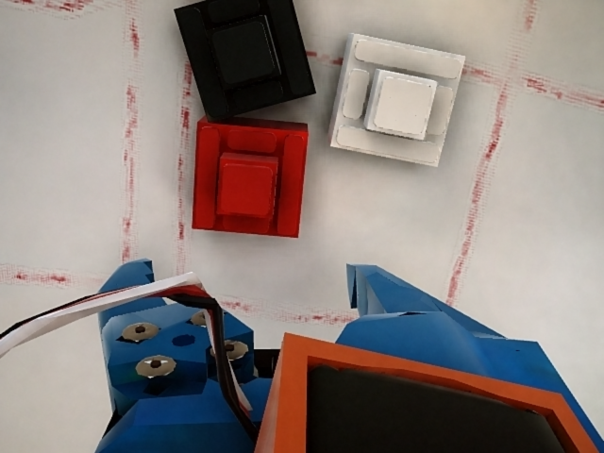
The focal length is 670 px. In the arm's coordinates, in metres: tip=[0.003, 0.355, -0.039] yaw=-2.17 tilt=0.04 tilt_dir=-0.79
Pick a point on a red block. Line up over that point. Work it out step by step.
Red block: at (255, 184)
Going straight down, the gripper lands at: (289, 223)
Error right in the picture ≈ -0.009 m
Error up in the picture ≈ 0.020 m
Picture right, in the arm's axes = (cos(yaw), sin(yaw)) = (cos(-2.17), sin(-2.17)) = (-0.564, -0.826)
Picture up, in the arm's axes = (-sin(yaw), cos(yaw)) = (0.826, -0.564)
Move = error right × picture right + error up × picture up = -0.009 × (-0.564, -0.826) + 0.020 × (0.826, -0.564) = (0.022, -0.004) m
New position = tip + move = (0.003, 0.355) + (0.022, -0.004) = (0.025, 0.351) m
Distance to move = √(0.022² + (-0.004)²) = 0.022 m
Already lined up (within 0.02 m)? 0.022 ≥ 0.02, so no
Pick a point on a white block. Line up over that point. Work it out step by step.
White block: at (407, 97)
Going straight down, the gripper lands at: (289, 223)
Error right in the picture ≈ 0.032 m
Error up in the picture ≈ 0.044 m
Picture right, in the arm's axes = (cos(yaw), sin(yaw)) = (cos(-2.17), sin(-2.17)) = (-0.564, -0.826)
Picture up, in the arm's axes = (-sin(yaw), cos(yaw)) = (0.826, -0.564)
Move = error right × picture right + error up × picture up = 0.032 × (-0.564, -0.826) + 0.044 × (0.826, -0.564) = (0.018, -0.051) m
New position = tip + move = (0.003, 0.355) + (0.018, -0.051) = (0.021, 0.304) m
Distance to move = √(0.018² + (-0.051)²) = 0.054 m
Already lined up (within 0.02 m)? 0.054 ≥ 0.02, so no
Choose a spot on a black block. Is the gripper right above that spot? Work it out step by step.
Black block: at (230, 74)
Going straight down, the gripper lands at: (289, 223)
Error right in the picture ≈ -0.015 m
Error up in the picture ≈ 0.050 m
Picture right, in the arm's axes = (cos(yaw), sin(yaw)) = (cos(-2.17), sin(-2.17)) = (-0.564, -0.826)
Picture up, in the arm's axes = (-sin(yaw), cos(yaw)) = (0.826, -0.564)
Move = error right × picture right + error up × picture up = -0.015 × (-0.564, -0.826) + 0.050 × (0.826, -0.564) = (0.050, -0.016) m
New position = tip + move = (0.003, 0.355) + (0.050, -0.016) = (0.053, 0.339) m
Distance to move = √(0.050² + (-0.016)²) = 0.052 m
Lined up (within 0.02 m)? 0.052 ≥ 0.02, so no
